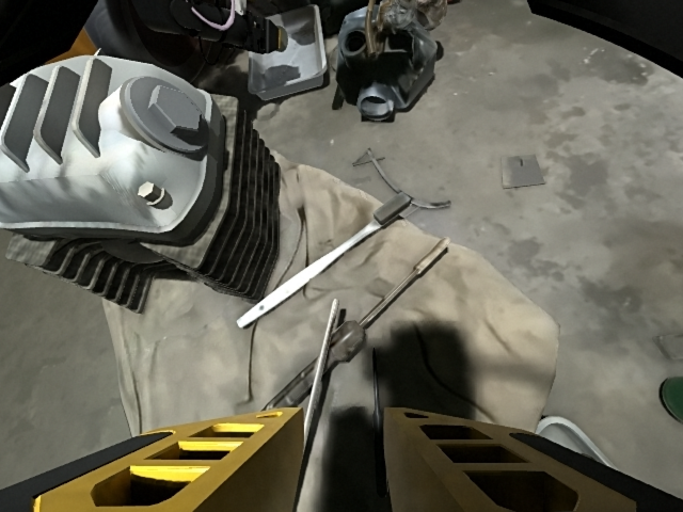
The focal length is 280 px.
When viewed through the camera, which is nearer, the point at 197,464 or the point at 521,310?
the point at 197,464

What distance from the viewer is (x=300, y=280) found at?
0.215 metres

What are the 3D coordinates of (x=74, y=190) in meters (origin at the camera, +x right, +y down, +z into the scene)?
(-0.132, -0.032, 0.145)

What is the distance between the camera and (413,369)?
18.0 cm

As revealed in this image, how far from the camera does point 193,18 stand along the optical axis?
49.8 centimetres

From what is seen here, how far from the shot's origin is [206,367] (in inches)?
8.37

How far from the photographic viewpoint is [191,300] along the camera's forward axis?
0.238m

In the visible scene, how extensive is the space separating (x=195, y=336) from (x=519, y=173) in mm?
629

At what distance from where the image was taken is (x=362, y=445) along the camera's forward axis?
0.565ft

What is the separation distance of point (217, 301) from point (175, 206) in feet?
0.339

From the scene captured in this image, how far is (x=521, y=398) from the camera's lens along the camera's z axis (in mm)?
163

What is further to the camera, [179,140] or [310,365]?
[310,365]

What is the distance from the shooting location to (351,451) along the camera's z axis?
172 mm

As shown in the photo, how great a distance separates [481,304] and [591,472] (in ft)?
0.521

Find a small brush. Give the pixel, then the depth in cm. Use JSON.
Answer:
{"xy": [391, 212], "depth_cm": 21.0}

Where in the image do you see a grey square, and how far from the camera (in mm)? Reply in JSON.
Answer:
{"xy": [512, 172], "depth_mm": 566}

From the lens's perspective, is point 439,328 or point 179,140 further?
point 439,328

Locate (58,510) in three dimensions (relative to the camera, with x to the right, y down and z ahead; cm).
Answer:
(-2.9, 2.6, 3.0)

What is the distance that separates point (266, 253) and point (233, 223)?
49mm
